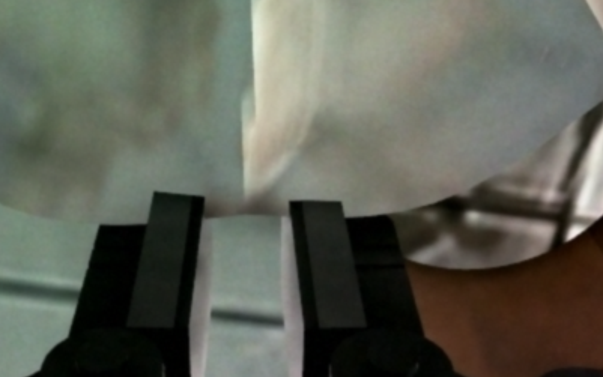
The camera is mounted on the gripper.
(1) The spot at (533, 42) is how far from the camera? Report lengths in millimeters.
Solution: Around 123mm.
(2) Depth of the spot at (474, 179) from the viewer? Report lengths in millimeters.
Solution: Around 124mm.
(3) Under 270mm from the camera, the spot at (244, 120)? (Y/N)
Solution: Y.
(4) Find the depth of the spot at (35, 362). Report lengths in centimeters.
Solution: Around 24.3cm.
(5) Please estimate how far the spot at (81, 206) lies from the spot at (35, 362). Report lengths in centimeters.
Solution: Around 13.1cm.
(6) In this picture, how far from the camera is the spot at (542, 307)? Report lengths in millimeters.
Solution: Around 221mm.
